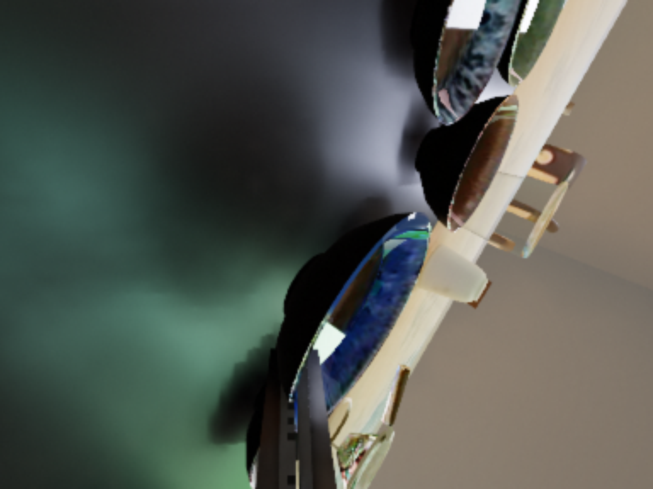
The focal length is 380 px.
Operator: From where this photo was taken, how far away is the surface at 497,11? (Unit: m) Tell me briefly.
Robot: The camera is 0.196 meters from the surface at 497,11.
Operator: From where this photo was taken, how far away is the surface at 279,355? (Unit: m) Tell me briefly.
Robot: The camera is 0.110 meters from the surface at 279,355.
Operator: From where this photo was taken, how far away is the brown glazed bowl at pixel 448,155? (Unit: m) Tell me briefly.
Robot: The camera is 0.213 meters from the brown glazed bowl at pixel 448,155.
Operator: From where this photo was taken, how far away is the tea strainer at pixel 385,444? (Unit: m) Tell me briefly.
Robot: The camera is 0.371 meters from the tea strainer at pixel 385,444.
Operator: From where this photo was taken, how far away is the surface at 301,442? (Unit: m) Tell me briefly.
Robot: The camera is 0.096 meters from the surface at 301,442.
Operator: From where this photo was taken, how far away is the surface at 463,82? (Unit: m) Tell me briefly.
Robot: The camera is 0.204 meters from the surface at 463,82.
